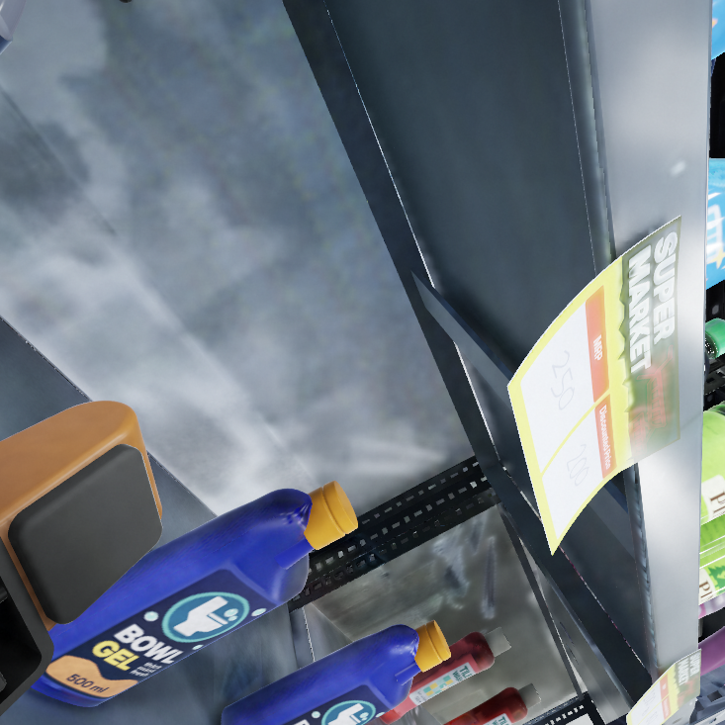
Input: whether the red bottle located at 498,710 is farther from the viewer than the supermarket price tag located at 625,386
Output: yes
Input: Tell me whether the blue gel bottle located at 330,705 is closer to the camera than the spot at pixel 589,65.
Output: no
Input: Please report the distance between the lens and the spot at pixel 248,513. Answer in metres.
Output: roughly 0.323 m
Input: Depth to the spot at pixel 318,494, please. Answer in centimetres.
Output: roughly 33.4 cm
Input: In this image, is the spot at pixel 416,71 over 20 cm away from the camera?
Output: yes
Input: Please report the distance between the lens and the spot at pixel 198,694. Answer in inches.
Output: roughly 19.0 in
